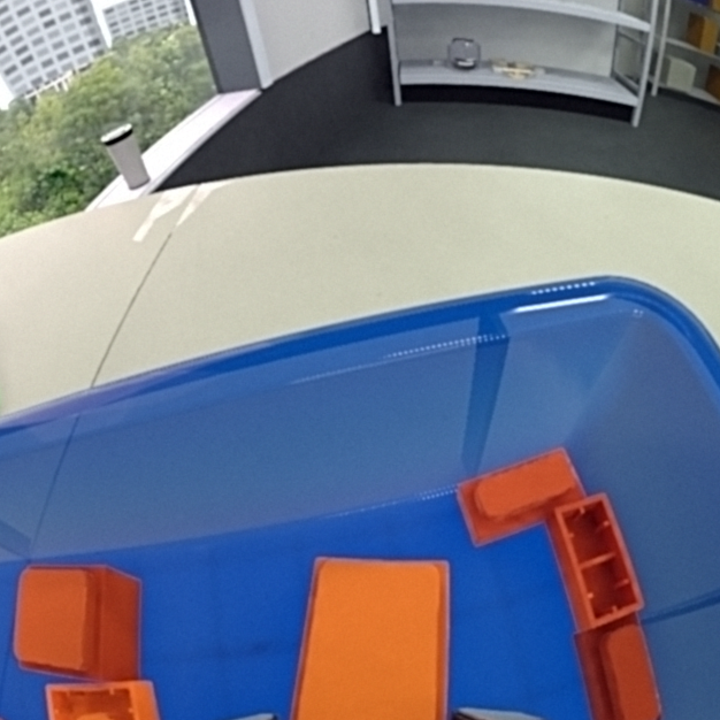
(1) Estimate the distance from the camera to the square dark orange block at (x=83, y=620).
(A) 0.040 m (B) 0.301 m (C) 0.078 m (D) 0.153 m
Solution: (C) 0.078 m
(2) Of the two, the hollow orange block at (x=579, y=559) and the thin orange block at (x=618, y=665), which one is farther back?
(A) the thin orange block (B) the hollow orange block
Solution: (B) the hollow orange block
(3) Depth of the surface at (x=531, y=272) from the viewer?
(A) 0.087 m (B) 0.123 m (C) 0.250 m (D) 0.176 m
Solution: (D) 0.176 m
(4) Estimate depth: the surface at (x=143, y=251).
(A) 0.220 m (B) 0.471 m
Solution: (A) 0.220 m
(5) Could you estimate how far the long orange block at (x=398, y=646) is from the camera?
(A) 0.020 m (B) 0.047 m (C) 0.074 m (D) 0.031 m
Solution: (C) 0.074 m
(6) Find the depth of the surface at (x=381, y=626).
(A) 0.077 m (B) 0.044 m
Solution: (A) 0.077 m
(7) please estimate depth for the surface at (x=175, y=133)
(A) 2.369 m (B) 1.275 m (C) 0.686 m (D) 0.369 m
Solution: (B) 1.275 m
